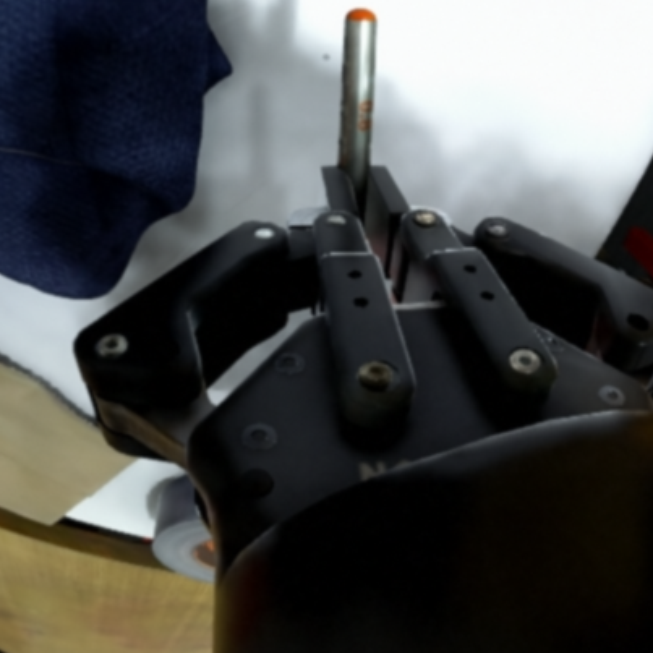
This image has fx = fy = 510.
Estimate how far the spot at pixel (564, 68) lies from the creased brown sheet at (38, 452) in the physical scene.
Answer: 465 millimeters
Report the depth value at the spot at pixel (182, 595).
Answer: The camera is 580 millimeters from the spot at pixel (182, 595).
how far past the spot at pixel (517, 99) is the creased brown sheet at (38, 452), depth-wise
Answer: That's about 140 millimeters.
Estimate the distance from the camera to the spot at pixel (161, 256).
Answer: Around 270 millimeters.
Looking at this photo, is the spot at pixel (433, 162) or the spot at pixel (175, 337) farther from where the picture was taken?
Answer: Probably the spot at pixel (433, 162).
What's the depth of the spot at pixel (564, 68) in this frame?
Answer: It's roughly 223 millimeters from the lens.
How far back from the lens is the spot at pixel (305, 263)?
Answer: The spot at pixel (305, 263) sits about 120 millimeters away.
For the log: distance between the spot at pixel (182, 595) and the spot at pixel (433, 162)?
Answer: Looks like 594 millimeters.
